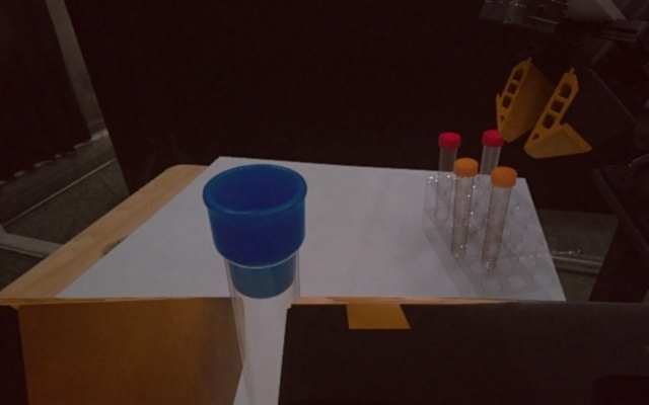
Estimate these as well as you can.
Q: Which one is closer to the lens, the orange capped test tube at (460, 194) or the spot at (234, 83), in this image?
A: The orange capped test tube at (460, 194)
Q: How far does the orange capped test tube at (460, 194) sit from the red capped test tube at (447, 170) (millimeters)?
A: Around 47 millimeters
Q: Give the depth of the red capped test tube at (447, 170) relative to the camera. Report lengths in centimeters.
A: Around 42.0 centimeters
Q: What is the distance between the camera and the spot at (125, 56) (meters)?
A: Around 1.397 meters
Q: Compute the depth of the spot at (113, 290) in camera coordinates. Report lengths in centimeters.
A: Around 41.9 centimeters
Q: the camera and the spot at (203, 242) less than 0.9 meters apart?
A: Yes
